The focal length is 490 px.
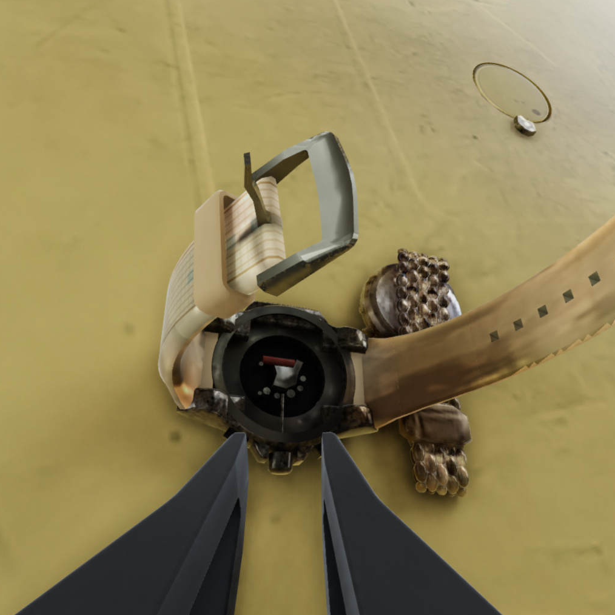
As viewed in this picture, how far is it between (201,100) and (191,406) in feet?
0.443

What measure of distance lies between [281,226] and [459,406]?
91mm

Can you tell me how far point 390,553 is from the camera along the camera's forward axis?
65mm

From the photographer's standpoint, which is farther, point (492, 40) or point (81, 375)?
point (492, 40)

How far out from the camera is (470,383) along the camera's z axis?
122 millimetres

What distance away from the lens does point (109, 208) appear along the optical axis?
161 millimetres

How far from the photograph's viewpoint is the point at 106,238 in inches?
6.10

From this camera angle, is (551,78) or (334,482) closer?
(334,482)

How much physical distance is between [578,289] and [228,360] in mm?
88

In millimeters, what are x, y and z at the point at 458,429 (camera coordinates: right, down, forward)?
(45, 36, 145)

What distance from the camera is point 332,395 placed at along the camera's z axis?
5.57 inches

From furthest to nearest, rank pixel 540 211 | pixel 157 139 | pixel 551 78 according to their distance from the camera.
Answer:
1. pixel 551 78
2. pixel 540 211
3. pixel 157 139

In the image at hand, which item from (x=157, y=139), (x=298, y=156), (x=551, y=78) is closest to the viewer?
(x=298, y=156)

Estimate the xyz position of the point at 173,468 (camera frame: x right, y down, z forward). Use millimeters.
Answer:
(-35, 41, 126)

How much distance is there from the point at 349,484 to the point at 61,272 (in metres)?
0.107

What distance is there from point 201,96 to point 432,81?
0.130 metres

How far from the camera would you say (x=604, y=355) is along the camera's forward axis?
0.638 feet

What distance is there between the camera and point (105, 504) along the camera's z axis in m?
0.118

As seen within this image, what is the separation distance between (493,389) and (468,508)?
0.043 meters

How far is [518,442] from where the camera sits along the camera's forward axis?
16.1 cm

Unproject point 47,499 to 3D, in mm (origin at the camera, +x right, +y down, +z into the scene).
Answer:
(-61, 45, 115)

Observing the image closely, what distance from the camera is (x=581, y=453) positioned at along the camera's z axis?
0.167 meters

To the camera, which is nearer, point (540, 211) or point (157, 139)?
point (157, 139)
